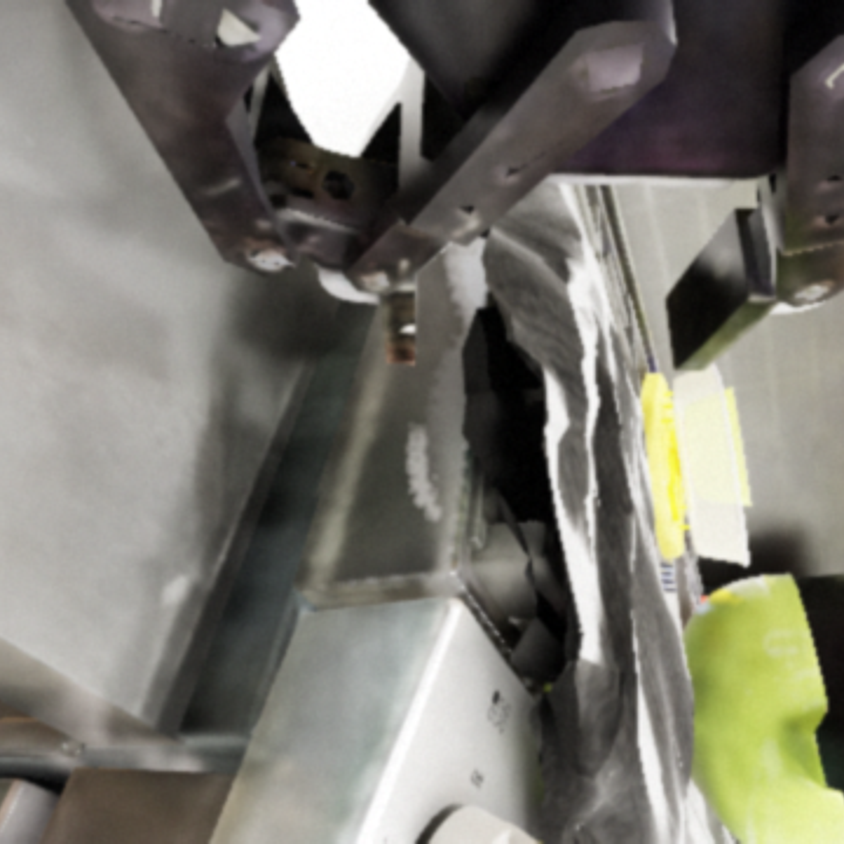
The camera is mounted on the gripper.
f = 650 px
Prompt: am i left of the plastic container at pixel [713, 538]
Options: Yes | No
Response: Yes

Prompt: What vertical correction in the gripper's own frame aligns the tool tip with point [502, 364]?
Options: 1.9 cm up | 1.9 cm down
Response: 1.9 cm up

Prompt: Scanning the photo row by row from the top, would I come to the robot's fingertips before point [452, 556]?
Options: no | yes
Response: yes

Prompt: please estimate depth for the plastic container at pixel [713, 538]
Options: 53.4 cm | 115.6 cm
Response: 53.4 cm

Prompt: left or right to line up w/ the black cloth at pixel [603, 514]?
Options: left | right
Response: right

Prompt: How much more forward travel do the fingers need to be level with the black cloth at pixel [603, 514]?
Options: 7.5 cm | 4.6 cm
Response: 7.5 cm

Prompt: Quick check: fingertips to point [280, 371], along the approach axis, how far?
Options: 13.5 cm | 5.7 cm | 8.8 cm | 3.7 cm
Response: 8.8 cm

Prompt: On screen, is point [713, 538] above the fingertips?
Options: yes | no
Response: no

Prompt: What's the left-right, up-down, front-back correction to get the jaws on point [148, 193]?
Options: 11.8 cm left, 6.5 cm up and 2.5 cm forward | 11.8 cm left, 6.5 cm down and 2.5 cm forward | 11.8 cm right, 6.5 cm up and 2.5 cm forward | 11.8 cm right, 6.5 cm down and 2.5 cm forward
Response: 11.8 cm left, 6.5 cm up and 2.5 cm forward

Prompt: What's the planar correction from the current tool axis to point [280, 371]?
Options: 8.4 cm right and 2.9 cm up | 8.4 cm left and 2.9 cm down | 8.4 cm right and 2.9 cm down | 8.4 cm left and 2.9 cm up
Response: 8.4 cm left and 2.9 cm up

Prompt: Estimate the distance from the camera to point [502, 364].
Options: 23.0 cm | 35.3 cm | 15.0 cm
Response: 23.0 cm

